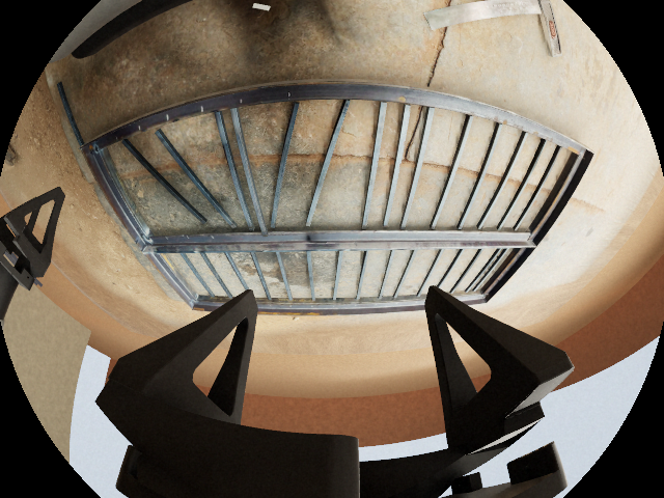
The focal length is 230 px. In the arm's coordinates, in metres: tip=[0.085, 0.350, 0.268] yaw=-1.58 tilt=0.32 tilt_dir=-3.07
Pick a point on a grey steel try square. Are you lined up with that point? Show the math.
Grey steel try square: pixel (460, 17)
Spot straight below the gripper: (330, 106)
Error right in the picture: about 0.212 m
Error up in the picture: about 0.184 m
Picture right, in the arm's axes = (cos(yaw), sin(yaw)) = (cos(-1.58), sin(-1.58)) = (-0.009, -1.000)
Picture up, in the arm's axes = (-sin(yaw), cos(yaw)) = (1.000, -0.009)
Move = error right * picture right + error up * picture up = 0.212 * (-0.009, -1.000) + 0.184 * (1.000, -0.009) = (0.182, -0.214) m
Goal = tip + move = (0.085, 0.350) + (0.182, -0.214) = (0.267, 0.136) m
Length of the move = sqrt(0.182^2 + (-0.214)^2) = 0.281 m
Lined up (within 0.02 m)? 0.281 >= 0.02, so no
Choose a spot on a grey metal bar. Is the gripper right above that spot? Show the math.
Grey metal bar: pixel (256, 206)
Spot straight below the gripper: (330, 106)
Error right in the picture: about -0.163 m
Error up in the picture: about -0.184 m
Picture right, in the arm's axes = (cos(yaw), sin(yaw)) = (cos(-1.58), sin(-1.58)) = (-0.009, -1.000)
Picture up, in the arm's axes = (-sin(yaw), cos(yaw)) = (1.000, -0.009)
Move = error right * picture right + error up * picture up = -0.163 * (-0.009, -1.000) + (-0.184) * (1.000, -0.009) = (-0.183, 0.165) m
Goal = tip + move = (0.085, 0.350) + (-0.183, 0.165) = (-0.098, 0.515) m
Length of the move = sqrt((-0.183)^2 + 0.165^2) = 0.246 m
Lined up (within 0.02 m)? 0.246 >= 0.02, so no
